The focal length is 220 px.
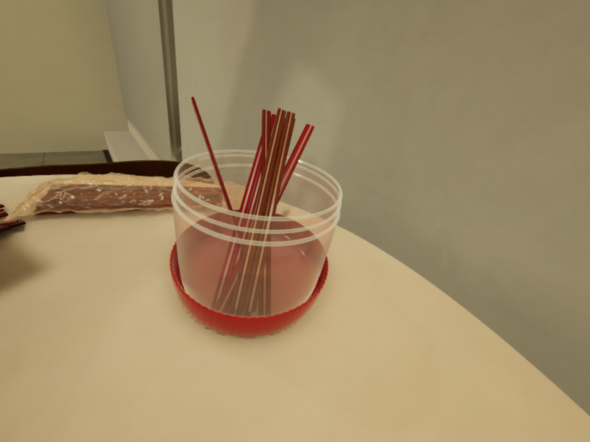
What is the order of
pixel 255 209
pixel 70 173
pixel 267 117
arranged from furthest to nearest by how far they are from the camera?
1. pixel 70 173
2. pixel 267 117
3. pixel 255 209

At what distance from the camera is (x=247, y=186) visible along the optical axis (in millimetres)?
129

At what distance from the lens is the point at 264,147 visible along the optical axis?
0.14m

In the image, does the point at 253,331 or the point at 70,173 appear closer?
the point at 253,331

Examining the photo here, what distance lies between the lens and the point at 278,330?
0.11 meters

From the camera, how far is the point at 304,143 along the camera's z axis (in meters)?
0.14

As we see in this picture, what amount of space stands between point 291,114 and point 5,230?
190mm

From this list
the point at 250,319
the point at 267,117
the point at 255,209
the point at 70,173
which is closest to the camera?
the point at 250,319

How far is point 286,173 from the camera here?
0.13 meters

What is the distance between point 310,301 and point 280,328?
0.063 ft

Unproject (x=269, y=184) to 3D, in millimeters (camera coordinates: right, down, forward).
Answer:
(-16, -22, 126)

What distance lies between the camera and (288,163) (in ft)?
0.44

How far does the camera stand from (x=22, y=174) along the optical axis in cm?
32.7

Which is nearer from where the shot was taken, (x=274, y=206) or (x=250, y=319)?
(x=250, y=319)

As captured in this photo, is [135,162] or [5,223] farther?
[135,162]

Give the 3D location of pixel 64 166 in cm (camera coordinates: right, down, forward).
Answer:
(-40.4, -9.6, 35.8)

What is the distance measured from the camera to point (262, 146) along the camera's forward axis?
13.5cm

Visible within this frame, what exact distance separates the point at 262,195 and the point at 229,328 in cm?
6.7

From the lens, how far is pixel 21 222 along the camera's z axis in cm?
13.4

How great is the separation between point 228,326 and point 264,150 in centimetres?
9.7

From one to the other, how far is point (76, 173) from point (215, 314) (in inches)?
18.50

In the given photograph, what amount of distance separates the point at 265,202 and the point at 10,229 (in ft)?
0.52

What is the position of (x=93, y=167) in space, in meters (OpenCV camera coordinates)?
(-0.374, -0.100, 0.381)
